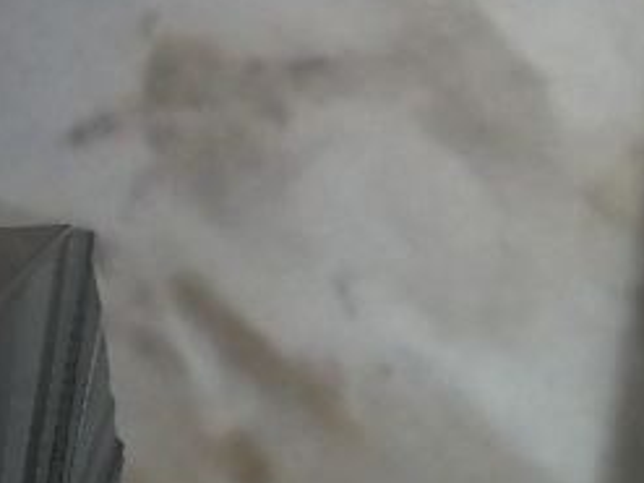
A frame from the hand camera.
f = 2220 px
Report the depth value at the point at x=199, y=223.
195 mm
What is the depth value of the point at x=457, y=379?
192 mm
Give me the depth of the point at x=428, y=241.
196 mm
